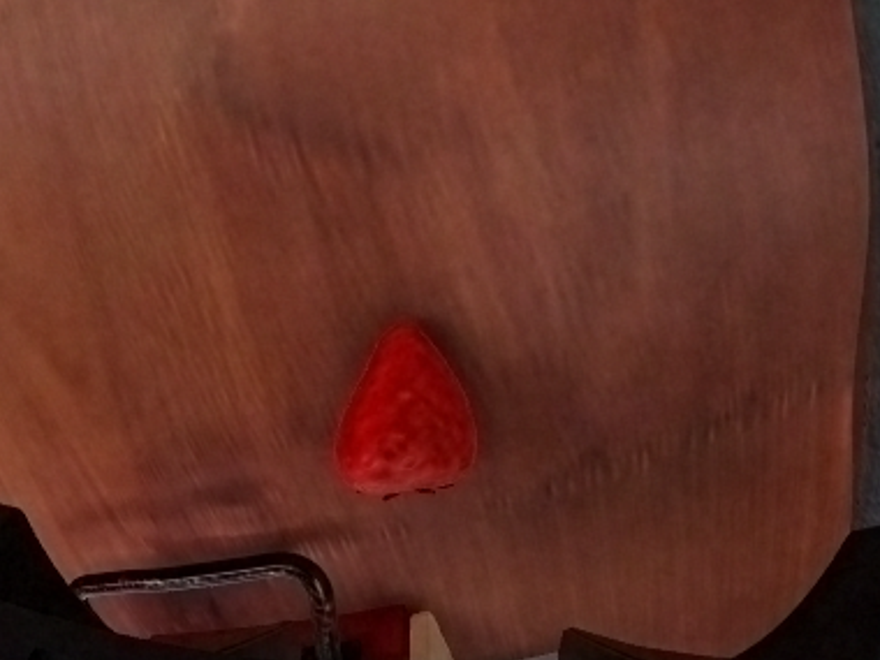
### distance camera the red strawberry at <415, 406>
~163 millimetres

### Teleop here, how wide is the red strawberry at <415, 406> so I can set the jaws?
~39 millimetres

